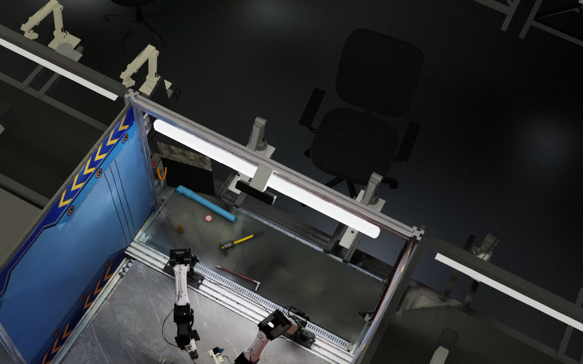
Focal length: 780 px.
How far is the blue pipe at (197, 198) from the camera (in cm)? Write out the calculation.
Actual size ≈ 34.6 cm
Edge pixels: (177, 188), (235, 218)
Size in pixels = √((235 - 177)² + (218 - 188)²) = 65 px
Distance from the camera = focal length × actual size / size in pixels = 780 × 34.6 / 65 = 415.2 cm
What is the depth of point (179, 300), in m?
3.360
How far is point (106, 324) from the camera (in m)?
3.664
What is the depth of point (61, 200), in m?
2.969
